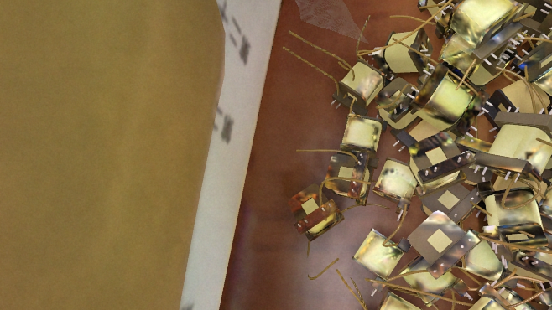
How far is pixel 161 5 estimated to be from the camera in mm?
85

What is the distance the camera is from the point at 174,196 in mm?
99

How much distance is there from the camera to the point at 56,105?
6.1 centimetres

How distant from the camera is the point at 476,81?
5.70 inches

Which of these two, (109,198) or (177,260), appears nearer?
(109,198)

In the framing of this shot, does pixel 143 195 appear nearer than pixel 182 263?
Yes

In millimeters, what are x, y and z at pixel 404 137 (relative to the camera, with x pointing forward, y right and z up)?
(136, 48, 6)

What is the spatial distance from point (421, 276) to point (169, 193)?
87 millimetres

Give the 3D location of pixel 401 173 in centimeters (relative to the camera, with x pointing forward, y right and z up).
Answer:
(13.4, 4.6, -0.7)

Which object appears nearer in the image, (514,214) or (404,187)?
(514,214)

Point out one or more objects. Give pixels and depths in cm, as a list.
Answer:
- heaped yellow coil (517, 219): 10.7 cm

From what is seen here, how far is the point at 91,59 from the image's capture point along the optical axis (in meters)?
0.067

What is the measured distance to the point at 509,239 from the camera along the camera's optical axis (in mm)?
113

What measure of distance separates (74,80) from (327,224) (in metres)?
0.106

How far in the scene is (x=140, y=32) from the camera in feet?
0.258

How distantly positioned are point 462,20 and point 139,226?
0.112m

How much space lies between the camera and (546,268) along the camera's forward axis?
11.2cm
